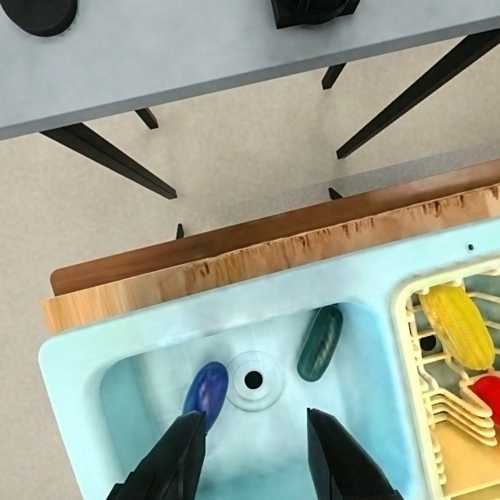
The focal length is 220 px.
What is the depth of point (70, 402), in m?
0.15
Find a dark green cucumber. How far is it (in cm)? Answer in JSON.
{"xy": [323, 341], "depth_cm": 18.5}
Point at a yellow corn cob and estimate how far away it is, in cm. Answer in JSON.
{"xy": [462, 314], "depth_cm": 17.1}
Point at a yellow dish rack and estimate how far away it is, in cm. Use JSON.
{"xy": [455, 471], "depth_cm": 16.9}
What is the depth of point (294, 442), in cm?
21.5
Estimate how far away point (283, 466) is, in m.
0.21
